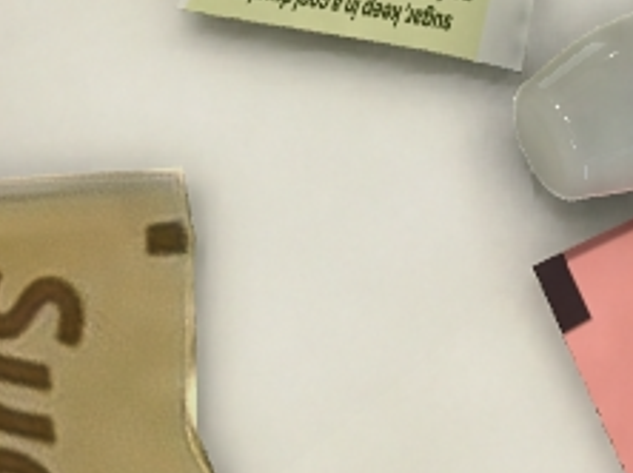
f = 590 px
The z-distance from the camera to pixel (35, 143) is 7.1cm.
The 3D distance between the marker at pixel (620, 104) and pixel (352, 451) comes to 4.5cm.
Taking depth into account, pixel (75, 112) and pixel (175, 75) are 1.4cm apart.
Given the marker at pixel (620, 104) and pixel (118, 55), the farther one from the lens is pixel (118, 55).
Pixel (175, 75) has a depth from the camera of 7.2cm.
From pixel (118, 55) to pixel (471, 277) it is 5.3cm.
